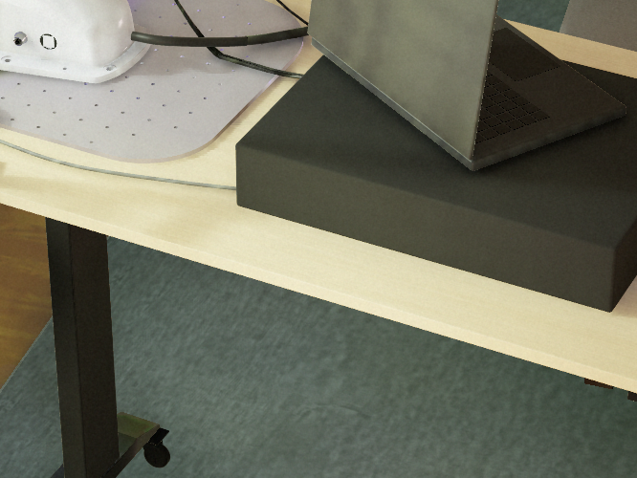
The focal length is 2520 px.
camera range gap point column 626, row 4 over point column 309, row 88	1.2m
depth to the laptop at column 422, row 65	2.9m
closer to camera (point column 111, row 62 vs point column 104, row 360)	Point column 111, row 62
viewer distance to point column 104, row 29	3.2m
